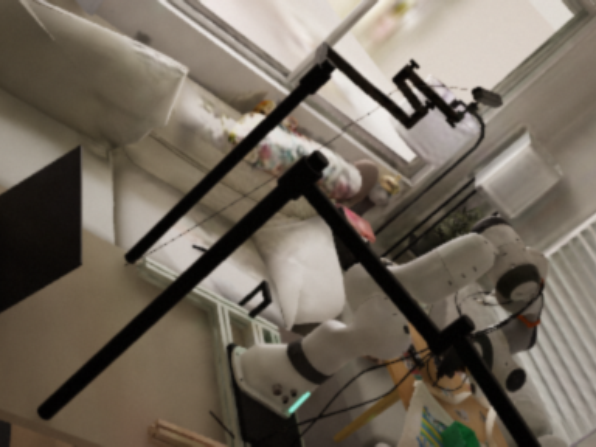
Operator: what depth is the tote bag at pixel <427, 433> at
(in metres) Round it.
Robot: Approx. 2.2m.
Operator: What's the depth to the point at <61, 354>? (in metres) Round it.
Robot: Approx. 1.7m.
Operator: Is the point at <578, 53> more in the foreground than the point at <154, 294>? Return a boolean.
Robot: False
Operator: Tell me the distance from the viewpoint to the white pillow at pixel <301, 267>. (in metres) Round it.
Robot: Approx. 3.5m.
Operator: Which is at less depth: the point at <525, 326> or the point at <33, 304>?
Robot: The point at <33, 304>.
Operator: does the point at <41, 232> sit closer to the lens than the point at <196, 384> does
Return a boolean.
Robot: True
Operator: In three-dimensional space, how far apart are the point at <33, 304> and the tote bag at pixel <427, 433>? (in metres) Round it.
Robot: Approx. 1.0m.
